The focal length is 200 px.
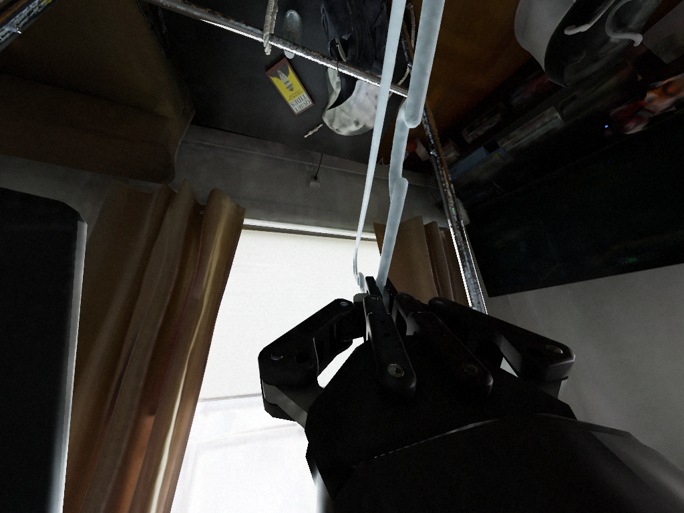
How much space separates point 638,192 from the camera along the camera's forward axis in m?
0.88

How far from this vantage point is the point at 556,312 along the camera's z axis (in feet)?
4.40

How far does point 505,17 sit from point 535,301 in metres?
1.70

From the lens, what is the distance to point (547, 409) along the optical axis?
0.06 m

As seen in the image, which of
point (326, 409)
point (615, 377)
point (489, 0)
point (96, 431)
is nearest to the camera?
point (326, 409)

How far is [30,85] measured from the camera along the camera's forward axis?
82.2cm

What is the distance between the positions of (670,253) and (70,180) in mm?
2835

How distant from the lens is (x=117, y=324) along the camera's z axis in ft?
2.41

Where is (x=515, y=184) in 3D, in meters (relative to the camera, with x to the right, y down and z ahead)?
(1.138, -0.471, 1.319)

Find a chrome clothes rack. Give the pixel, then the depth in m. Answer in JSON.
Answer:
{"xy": [428, 123], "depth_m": 0.490}

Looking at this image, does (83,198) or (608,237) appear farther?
(83,198)

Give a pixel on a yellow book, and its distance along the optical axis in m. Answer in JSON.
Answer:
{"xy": [290, 78], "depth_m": 0.818}

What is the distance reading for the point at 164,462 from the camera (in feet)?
2.07

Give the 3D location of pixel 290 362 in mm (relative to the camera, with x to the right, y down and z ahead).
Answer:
(-19, 39, 75)

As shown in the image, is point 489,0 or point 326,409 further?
point 489,0

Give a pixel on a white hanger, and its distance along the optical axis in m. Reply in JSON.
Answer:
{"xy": [418, 79], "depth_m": 0.074}

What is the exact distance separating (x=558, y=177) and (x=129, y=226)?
2.20 m

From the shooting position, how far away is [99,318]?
2.609 feet

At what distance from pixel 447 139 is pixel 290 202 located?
4.223ft

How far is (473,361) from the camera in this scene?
0.07 m
